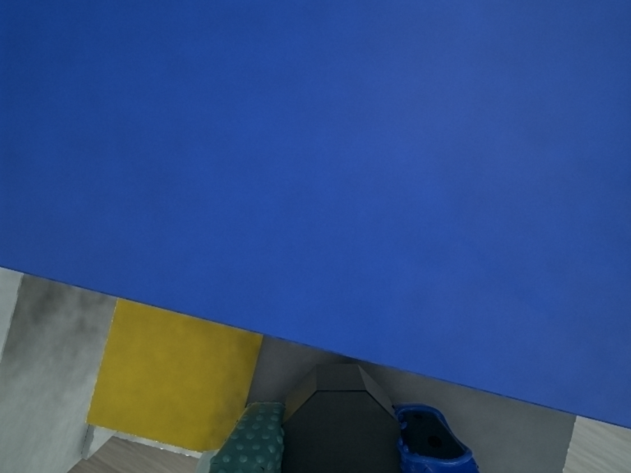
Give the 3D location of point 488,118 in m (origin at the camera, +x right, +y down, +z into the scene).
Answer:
(0.021, -0.014, 0.061)

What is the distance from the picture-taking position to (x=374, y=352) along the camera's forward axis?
0.209ft

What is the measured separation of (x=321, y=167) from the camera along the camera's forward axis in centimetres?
6.2

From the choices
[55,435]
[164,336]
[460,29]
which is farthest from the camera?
[55,435]

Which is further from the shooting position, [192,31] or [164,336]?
[164,336]

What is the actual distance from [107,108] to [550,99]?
54 millimetres

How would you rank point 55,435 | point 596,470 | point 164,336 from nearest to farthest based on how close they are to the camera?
point 164,336 < point 55,435 < point 596,470

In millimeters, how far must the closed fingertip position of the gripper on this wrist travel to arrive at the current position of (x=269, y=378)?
21

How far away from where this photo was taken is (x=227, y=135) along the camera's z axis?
0.062 metres

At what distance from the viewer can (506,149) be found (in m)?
0.061

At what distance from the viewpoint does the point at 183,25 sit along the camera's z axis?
0.061 meters

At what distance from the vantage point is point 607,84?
0.199 ft

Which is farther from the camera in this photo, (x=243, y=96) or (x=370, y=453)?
(x=370, y=453)

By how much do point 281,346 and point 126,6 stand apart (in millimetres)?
89

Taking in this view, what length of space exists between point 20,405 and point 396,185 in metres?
0.132

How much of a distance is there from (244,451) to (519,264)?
2.40 inches

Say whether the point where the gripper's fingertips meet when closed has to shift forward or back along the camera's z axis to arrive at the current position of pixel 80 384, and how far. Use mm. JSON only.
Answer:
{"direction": "forward", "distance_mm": 62}

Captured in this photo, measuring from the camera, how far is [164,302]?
64 mm

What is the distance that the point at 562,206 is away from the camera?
0.202ft

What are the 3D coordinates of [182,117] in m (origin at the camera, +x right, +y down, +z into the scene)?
(-0.016, -0.015, 0.062)

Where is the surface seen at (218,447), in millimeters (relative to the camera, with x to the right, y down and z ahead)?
(-24, 52, 125)

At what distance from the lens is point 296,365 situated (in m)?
0.128

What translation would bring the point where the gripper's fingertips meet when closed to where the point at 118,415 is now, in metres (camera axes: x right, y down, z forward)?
(-0.052, 0.003, 0.004)

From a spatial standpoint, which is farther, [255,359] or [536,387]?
[255,359]

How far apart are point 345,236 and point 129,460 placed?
0.288m

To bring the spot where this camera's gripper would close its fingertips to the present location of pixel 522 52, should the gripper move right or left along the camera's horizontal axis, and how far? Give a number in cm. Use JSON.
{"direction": "right", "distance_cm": 1.9}
